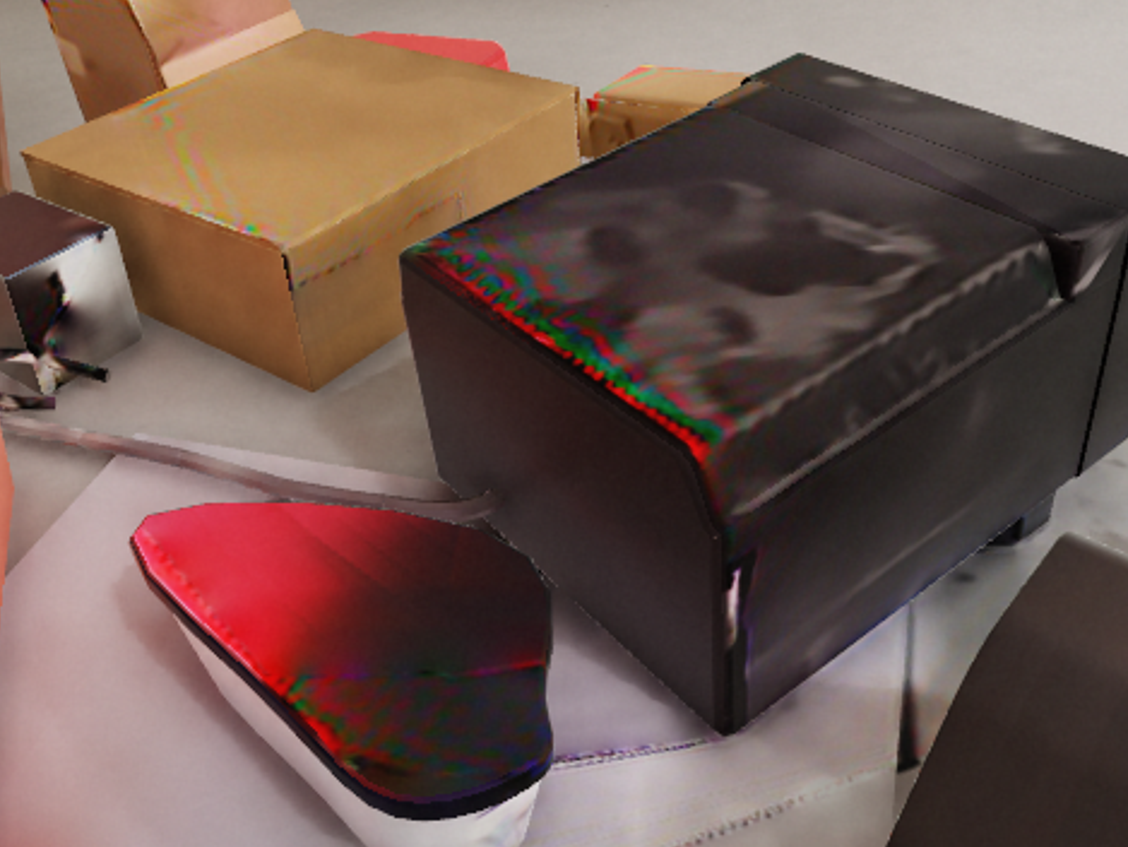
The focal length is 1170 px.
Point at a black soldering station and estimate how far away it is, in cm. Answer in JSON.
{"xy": [874, 371], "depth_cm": 23.0}
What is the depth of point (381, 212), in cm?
37.7
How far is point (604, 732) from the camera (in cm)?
25.6
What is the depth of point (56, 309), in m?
0.387
